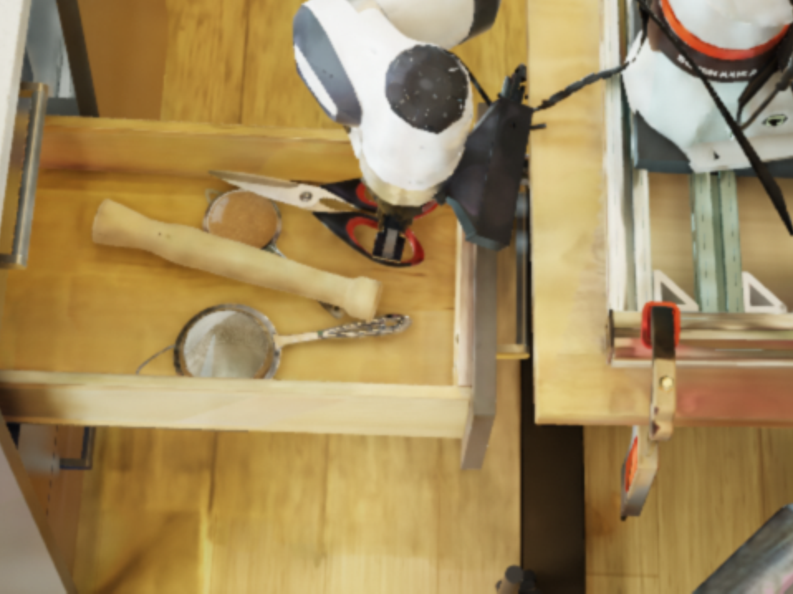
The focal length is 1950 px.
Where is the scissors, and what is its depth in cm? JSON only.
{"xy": [346, 189], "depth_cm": 187.3}
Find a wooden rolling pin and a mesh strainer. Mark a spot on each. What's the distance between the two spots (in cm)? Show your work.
Wooden rolling pin: at (174, 239), depth ~ 183.6 cm
Mesh strainer: at (255, 343), depth ~ 180.3 cm
Offset across the image ~ 12.5 cm
Depth offset = 183.6 - 180.3 = 3.3 cm
Distance = sqrt(offset across the image**2 + depth offset**2) = sqrt(12.5**2 + 3.3**2) = 12.9 cm
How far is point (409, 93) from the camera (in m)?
1.539
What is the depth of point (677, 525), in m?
2.432
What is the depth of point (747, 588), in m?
1.017
